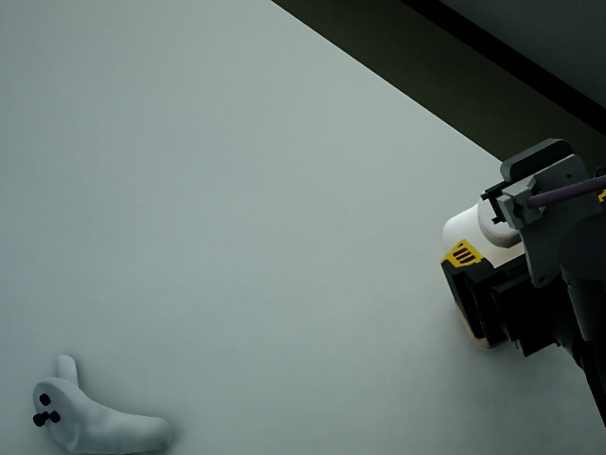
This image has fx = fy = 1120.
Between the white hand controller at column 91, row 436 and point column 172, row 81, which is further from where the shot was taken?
point column 172, row 81
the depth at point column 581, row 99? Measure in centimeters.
178.5 centimeters
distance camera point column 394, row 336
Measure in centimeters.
98.5 centimeters
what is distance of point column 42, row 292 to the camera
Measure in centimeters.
105.6 centimeters
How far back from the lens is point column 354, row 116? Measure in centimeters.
107.4 centimeters
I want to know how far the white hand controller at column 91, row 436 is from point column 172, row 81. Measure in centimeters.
37.0 centimeters
